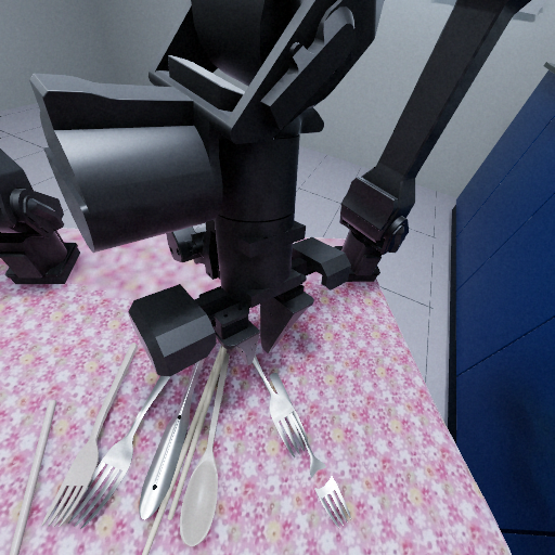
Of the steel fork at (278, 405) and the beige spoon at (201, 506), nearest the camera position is the beige spoon.
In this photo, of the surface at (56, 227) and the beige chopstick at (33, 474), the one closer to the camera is the beige chopstick at (33, 474).
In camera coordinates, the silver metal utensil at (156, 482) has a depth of 0.24 m.
